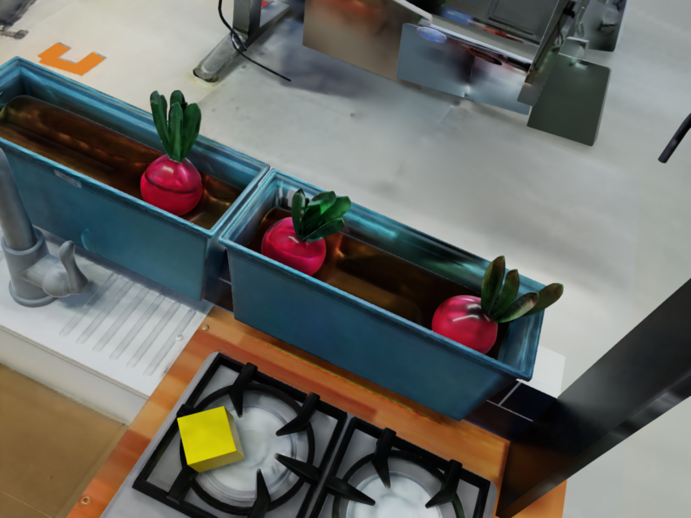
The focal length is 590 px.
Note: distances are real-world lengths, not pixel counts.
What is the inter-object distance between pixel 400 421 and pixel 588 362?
97.6 centimetres

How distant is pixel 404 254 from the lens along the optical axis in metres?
0.528

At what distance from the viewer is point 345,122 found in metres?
1.810

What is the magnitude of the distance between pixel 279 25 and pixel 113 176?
175.1 centimetres

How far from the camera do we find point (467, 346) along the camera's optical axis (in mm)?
468

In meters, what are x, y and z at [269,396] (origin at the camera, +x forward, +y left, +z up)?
(0.554, 0.072, -0.130)

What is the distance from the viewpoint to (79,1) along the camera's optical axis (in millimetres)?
1945

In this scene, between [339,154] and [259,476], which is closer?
[259,476]

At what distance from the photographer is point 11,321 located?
22.17 inches

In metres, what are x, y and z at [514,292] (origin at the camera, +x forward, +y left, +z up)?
(0.433, -0.124, -0.025)

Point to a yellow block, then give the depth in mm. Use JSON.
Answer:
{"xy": [218, 445], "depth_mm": 471}

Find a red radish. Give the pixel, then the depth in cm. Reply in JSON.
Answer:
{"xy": [304, 246], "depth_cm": 47.8}

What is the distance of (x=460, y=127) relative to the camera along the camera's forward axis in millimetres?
1916

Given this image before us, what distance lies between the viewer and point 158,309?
1.984 feet

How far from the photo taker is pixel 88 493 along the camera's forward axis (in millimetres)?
484

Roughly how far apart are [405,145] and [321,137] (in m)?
0.260

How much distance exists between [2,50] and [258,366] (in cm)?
160.6

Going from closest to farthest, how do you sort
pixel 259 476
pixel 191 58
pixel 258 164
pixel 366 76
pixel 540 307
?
pixel 540 307 → pixel 259 476 → pixel 258 164 → pixel 191 58 → pixel 366 76

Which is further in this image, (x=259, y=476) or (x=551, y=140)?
(x=551, y=140)
